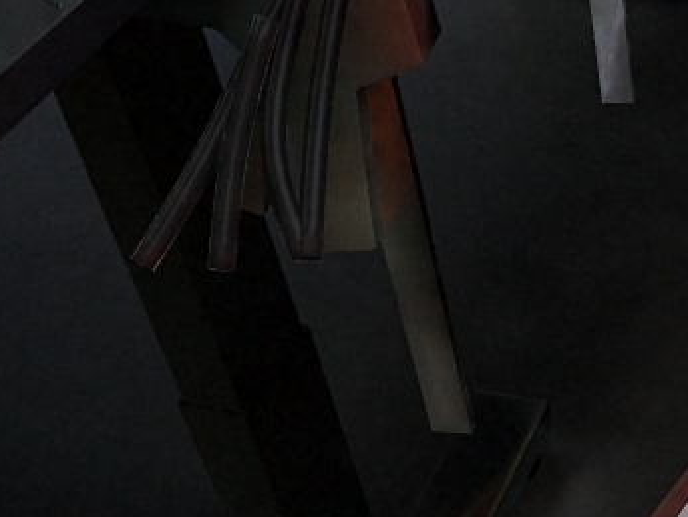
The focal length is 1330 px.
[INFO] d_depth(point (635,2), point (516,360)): 51 cm
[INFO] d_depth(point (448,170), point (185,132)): 91 cm
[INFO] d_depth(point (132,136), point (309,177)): 24 cm
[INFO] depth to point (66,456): 133 cm
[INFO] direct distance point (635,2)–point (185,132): 125 cm
